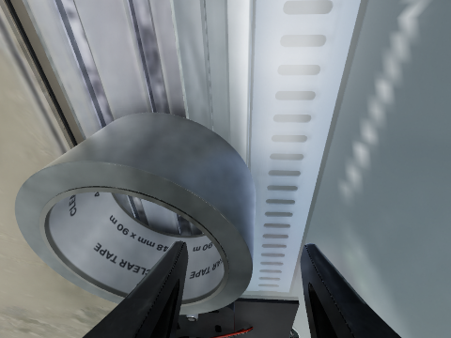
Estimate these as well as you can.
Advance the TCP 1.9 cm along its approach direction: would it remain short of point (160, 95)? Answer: Yes.
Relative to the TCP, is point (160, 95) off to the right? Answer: No.
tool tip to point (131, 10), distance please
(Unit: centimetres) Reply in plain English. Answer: Approximately 11.2 cm.
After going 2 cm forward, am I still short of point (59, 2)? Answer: Yes.
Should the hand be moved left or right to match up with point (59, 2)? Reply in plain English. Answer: That's left.
